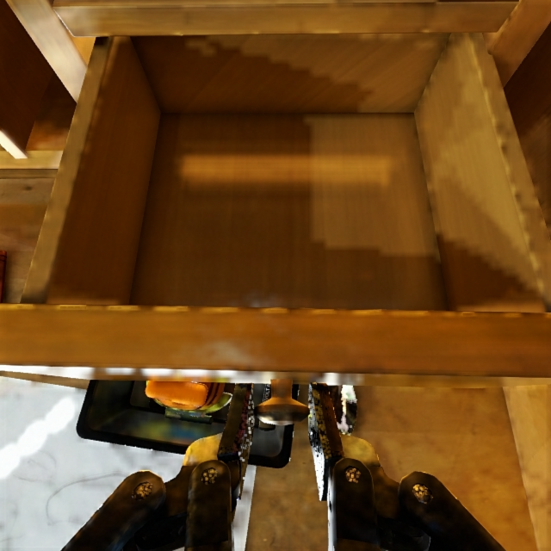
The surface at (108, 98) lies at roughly 158 mm from the camera.
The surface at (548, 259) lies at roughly 120 mm from the camera.
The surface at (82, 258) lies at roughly 138 mm from the camera.
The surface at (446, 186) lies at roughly 182 mm from the camera.
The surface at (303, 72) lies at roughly 200 mm from the camera.
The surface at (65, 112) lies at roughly 236 mm from the camera.
